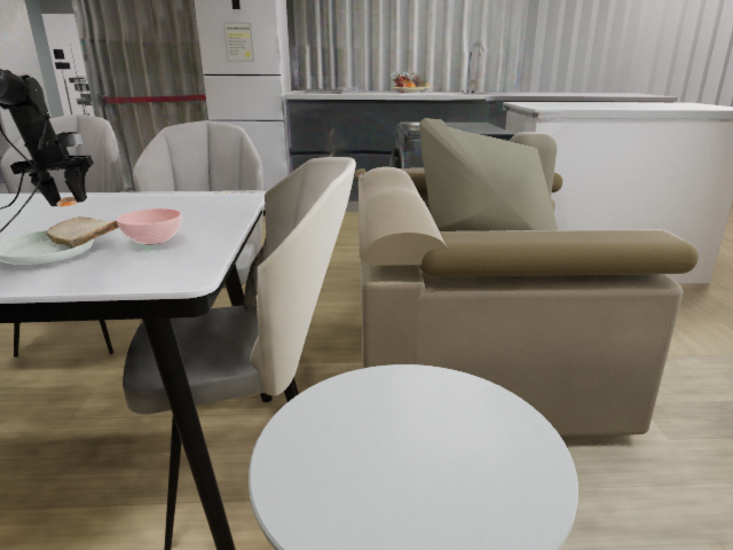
[request] Answer this for the image: the surface at (472,452) closer to the camera than the pink bowl at (156,220)?
[reply] Yes
[request] The surface at (245,150) is how far from the dining chair at (268,338)? Answer in meters.
[reply] About 1.125 m, straight-line.
[request] How far away does the dining chair at (268,338) sit from the point where this was shot? Answer in meters.
[reply] Estimated at 1.092 m.
